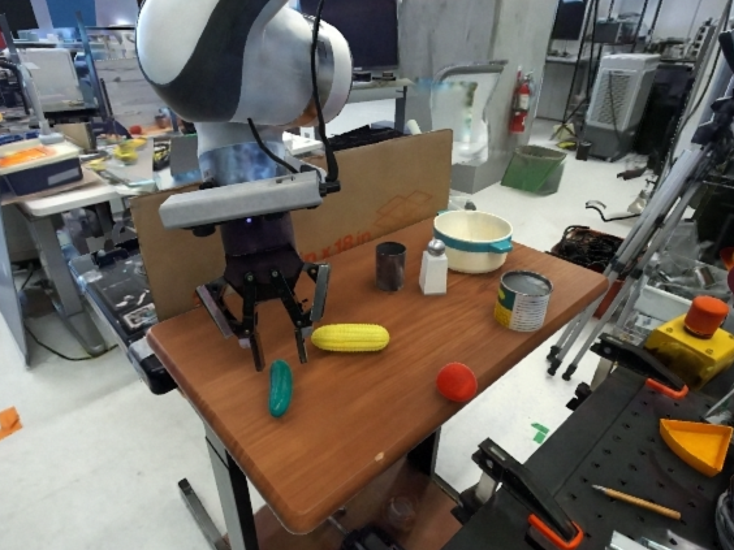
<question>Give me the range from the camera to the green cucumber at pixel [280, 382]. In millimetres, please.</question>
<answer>Around 461 millimetres</answer>
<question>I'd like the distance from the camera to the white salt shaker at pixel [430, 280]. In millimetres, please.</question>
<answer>Around 640 millimetres</answer>
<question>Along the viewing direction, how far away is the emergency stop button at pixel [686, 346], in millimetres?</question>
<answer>Around 555 millimetres</answer>
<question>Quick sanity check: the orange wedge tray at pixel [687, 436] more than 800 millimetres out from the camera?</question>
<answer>No</answer>
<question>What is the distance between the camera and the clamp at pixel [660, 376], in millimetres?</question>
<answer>Around 542 millimetres</answer>
